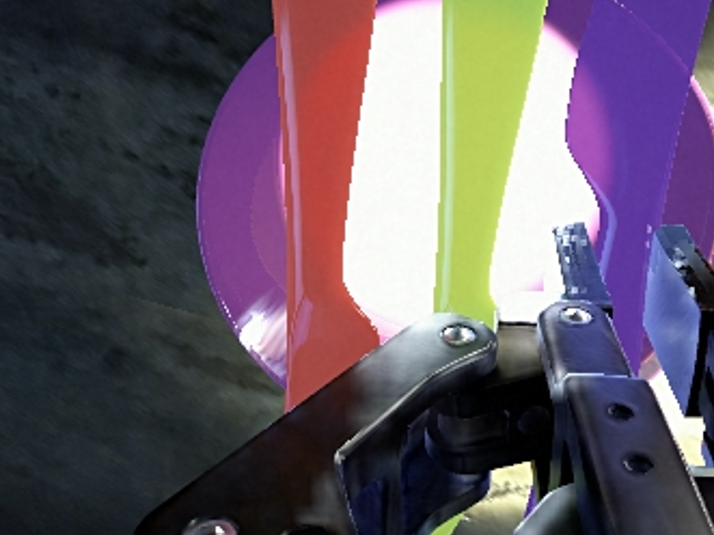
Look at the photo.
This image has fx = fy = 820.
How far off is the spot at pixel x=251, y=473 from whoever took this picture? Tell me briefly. Around 9.5cm.
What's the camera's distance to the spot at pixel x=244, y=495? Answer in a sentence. I'd say 9.2cm.
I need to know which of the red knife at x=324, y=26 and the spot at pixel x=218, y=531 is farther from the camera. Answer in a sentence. The more distant is the red knife at x=324, y=26.
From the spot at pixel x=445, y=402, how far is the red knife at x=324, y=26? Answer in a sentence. It's about 7.9cm.
